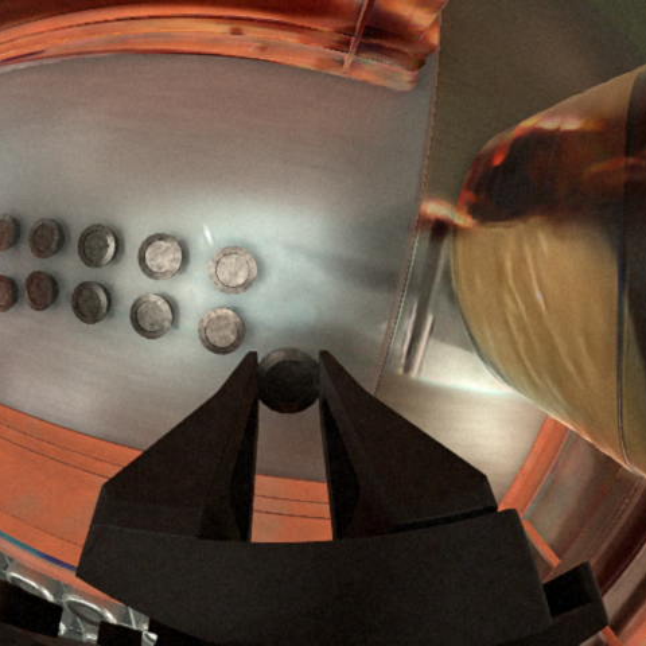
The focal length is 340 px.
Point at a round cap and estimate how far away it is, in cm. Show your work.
Pixel: (222, 272)
Opposite edges: (208, 270), (256, 270)
Span in the image = 256 - 208 = 48 px
Actual span: about 2.3 cm
Distance from the camera = focal length * actual span / span in the image = 340 * 2.3 / 48 = 16.3 cm
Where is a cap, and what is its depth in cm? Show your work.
Pixel: (226, 337)
Opposite edges: (197, 331), (244, 331)
Span in the image = 244 - 197 = 47 px
Actual span: about 2.4 cm
Distance from the camera = focal length * actual span / span in the image = 340 * 2.4 / 47 = 17.4 cm
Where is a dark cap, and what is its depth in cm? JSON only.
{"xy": [290, 392], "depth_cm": 11.6}
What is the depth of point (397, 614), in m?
0.031
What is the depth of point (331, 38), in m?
0.125
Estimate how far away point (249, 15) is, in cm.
11.0
